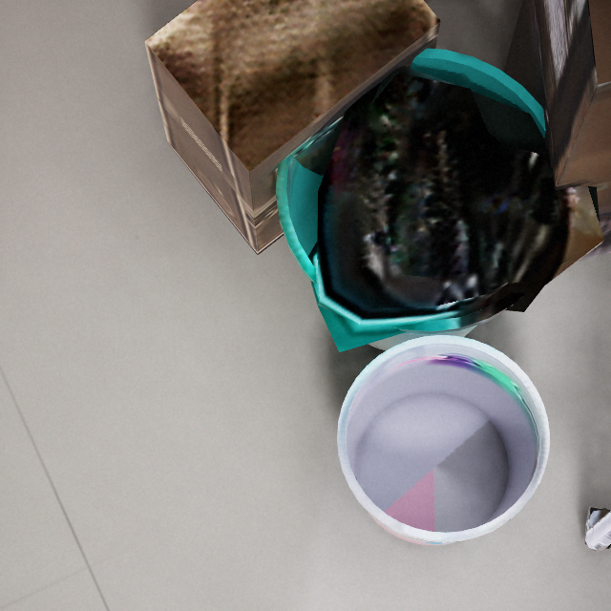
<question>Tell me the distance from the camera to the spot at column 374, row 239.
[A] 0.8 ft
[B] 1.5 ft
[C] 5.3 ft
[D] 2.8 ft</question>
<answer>C</answer>
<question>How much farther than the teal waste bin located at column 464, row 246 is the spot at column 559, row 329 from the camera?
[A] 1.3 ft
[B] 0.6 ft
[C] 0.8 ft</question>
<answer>C</answer>
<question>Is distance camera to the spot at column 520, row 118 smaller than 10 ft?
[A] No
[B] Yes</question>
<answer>B</answer>
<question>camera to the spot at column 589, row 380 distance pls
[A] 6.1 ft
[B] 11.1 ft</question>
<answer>A</answer>
